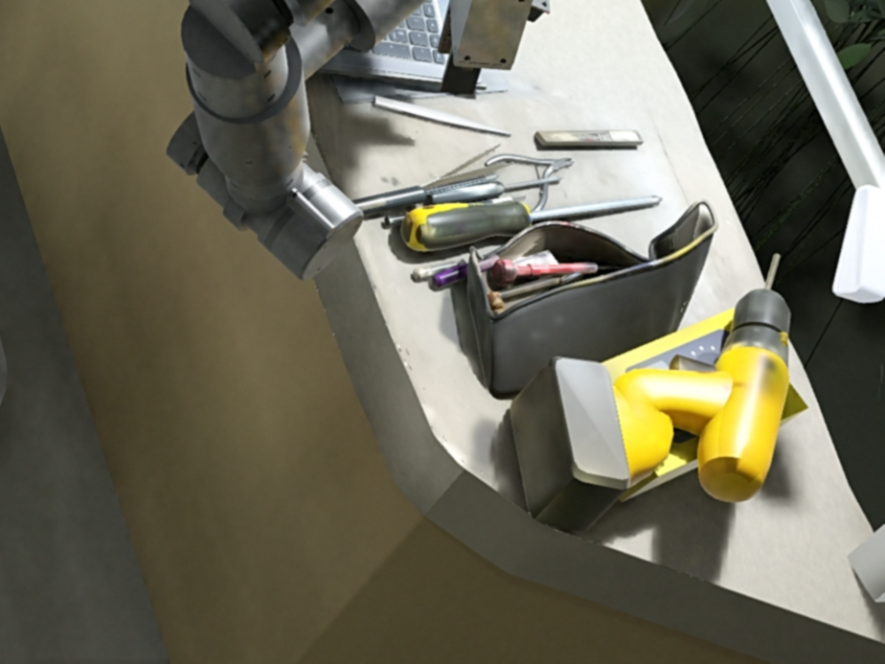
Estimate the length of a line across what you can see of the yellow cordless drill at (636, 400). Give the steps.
Physical size ≈ 21.0 cm
Edges: (512, 423), (788, 372)
Apparent size = √((788 - 512)² + (423 - 372)²) = 281 px
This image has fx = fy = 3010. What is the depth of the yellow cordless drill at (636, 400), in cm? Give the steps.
Distance = focal length × physical size / apparent size = 3010 × 21.0 / 281 = 224.9 cm
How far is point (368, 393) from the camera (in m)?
2.269
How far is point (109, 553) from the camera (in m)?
2.675
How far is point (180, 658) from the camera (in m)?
2.616
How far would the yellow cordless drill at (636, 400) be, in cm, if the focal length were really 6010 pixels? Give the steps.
Distance = focal length × physical size / apparent size = 6010 × 21.0 / 281 = 449.1 cm
